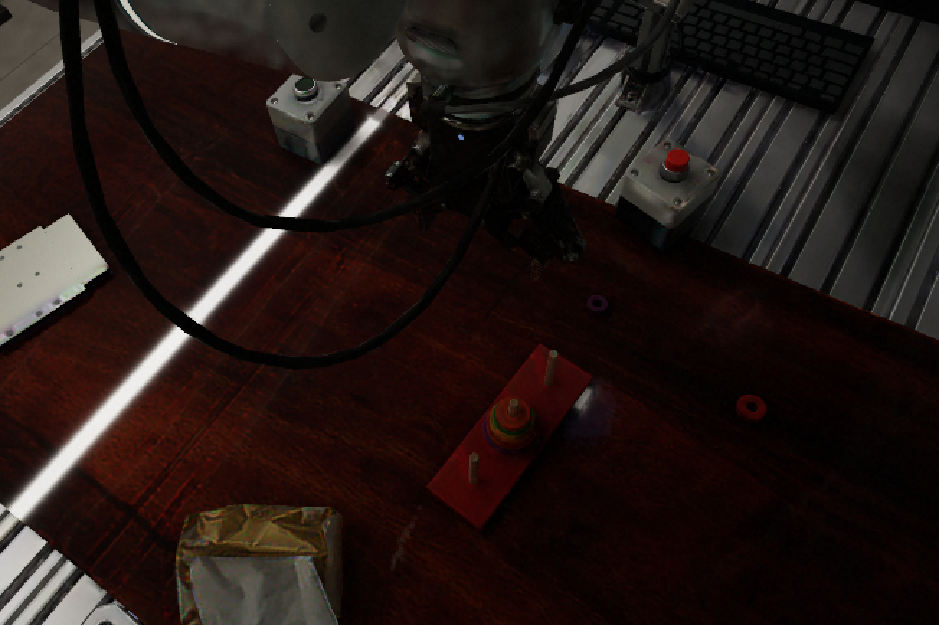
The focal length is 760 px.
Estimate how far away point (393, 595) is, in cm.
64.3
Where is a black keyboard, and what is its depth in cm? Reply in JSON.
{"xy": [775, 45], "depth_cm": 91.5}
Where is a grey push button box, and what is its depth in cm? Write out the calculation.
Location: (300, 108)
Edges: (281, 86), (344, 141)
Size in pixels = √((344 - 281)² + (141 - 86)²) = 84 px
Real size ≈ 9.8 cm
Depth = focal length · real size / size in pixels = 760 · 9.8 / 84 = 88.7 cm
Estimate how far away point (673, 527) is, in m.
0.649
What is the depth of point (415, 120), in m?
0.505
